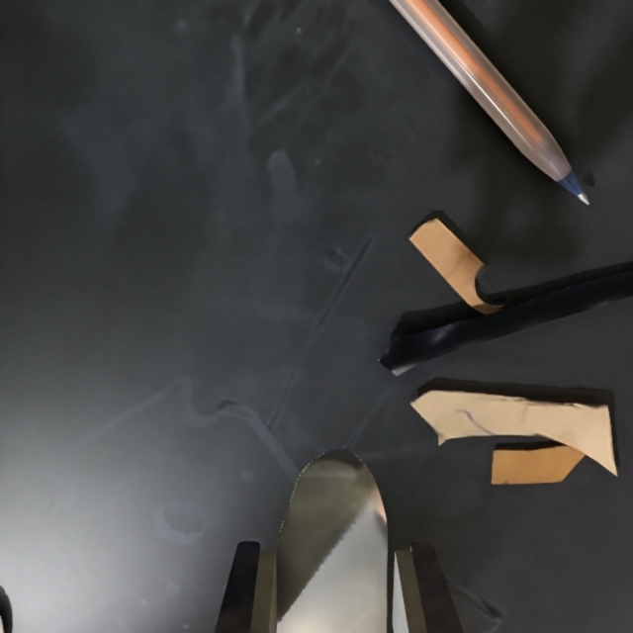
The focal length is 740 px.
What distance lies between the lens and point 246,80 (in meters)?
0.197

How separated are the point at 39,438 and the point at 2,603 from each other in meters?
0.064

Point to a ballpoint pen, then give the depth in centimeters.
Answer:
[479, 85], 18.9 centimeters

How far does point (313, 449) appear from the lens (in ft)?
0.756

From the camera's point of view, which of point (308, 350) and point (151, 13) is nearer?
point (151, 13)

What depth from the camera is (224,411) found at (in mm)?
227

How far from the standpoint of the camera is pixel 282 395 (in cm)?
22.5

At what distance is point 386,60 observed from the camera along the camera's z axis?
19.5cm

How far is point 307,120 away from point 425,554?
0.117 meters

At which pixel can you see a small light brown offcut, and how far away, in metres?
(514, 466), 0.229 metres

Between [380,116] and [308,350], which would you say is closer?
[380,116]

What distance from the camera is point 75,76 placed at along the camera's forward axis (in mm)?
197

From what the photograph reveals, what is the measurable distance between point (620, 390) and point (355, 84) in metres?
0.120

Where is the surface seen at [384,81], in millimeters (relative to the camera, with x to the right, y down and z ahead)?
(18, -62, 197)

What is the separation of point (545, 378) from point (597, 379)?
0.016 meters

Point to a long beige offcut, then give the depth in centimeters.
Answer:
(594, 424), 22.3 centimeters

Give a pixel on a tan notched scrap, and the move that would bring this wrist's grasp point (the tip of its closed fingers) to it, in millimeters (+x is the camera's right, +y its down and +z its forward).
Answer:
(463, 260), offset (38, -69, 64)

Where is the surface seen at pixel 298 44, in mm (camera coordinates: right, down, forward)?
(-5, -71, 194)

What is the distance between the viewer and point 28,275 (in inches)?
8.41

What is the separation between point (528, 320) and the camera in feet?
0.697

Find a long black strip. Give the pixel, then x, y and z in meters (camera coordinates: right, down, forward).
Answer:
(524,315), at (0.060, 0.000, 0.212)
